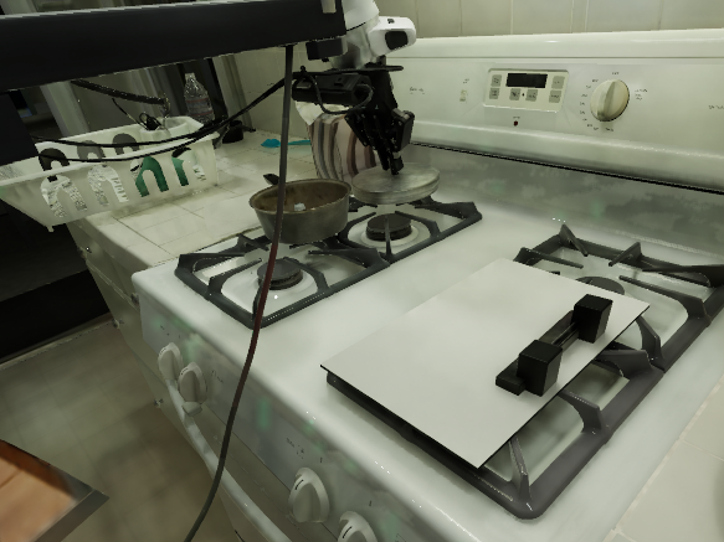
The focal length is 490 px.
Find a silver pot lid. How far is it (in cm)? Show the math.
Pixel: (393, 182)
Edge pixels: (352, 179), (440, 179)
Span in the image = 440 - 352 = 88 px
Real span ≈ 15.2 cm
Depth = focal length · real span / span in the image = 490 · 15.2 / 88 = 84.6 cm
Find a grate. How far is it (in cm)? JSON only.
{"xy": [471, 212], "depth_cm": 85.9}
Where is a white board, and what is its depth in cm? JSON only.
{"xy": [461, 364], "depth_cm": 47.1}
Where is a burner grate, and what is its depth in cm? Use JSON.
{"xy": [626, 401], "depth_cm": 44.9}
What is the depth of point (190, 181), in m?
1.076
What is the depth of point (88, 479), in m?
1.645
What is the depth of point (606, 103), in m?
0.647
